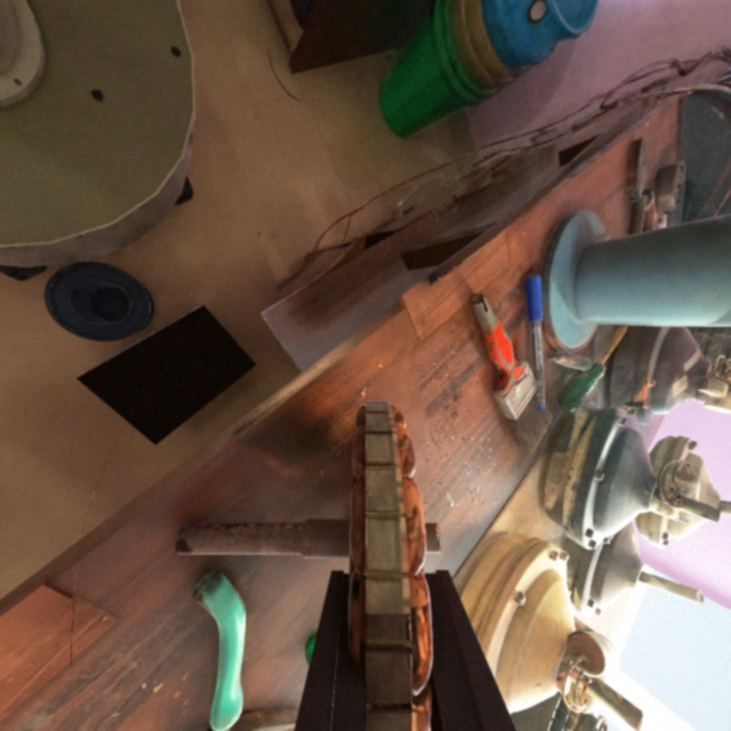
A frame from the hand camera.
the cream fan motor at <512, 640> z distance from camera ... 25.8 cm
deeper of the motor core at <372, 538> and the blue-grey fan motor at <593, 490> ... the blue-grey fan motor
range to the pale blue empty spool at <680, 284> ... 23.4 cm
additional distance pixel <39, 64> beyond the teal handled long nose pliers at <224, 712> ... 18.1 cm
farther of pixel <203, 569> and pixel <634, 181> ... pixel <634, 181>
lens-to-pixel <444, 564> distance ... 27.6 cm
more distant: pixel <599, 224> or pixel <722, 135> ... pixel <722, 135>
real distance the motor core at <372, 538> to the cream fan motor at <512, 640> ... 29.9 cm
